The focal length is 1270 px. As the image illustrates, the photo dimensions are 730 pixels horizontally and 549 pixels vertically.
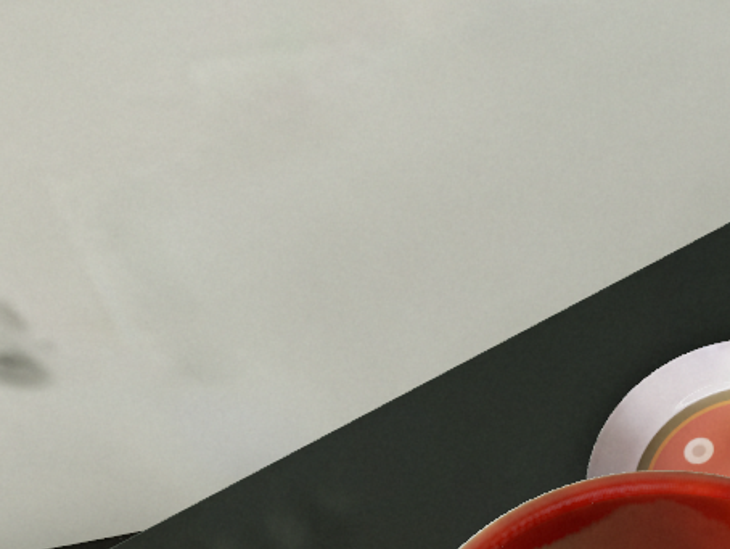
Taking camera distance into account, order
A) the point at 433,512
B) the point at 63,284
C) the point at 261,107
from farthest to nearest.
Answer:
the point at 63,284
the point at 261,107
the point at 433,512

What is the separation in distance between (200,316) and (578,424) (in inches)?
32.78

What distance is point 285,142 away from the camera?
1020 millimetres

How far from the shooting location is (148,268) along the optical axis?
116.8cm

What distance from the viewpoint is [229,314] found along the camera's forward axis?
1.21 m

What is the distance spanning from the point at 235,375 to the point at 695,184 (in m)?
0.52

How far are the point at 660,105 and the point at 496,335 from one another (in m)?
0.32

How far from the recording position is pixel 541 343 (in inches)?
17.50

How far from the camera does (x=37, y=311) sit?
124.2 centimetres

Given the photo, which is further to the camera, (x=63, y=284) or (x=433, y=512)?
(x=63, y=284)

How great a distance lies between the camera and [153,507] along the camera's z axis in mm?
1526

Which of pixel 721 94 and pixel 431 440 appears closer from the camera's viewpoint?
pixel 431 440

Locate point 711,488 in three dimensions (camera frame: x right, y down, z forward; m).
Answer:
(0.049, 0.030, 0.177)

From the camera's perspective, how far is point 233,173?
1.05 metres

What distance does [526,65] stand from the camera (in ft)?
3.04

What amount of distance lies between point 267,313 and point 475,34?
0.39 m

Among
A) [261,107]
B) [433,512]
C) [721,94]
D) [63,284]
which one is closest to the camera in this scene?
[433,512]

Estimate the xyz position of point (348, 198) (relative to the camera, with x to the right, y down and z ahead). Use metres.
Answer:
(-0.014, -0.063, 1.061)

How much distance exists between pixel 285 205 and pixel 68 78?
20.1 cm

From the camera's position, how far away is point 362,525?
0.43 meters

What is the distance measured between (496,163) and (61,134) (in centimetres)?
35.0

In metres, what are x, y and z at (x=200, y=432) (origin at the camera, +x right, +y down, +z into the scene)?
(-0.177, 0.170, 1.379)

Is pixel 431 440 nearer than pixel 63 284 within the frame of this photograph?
Yes
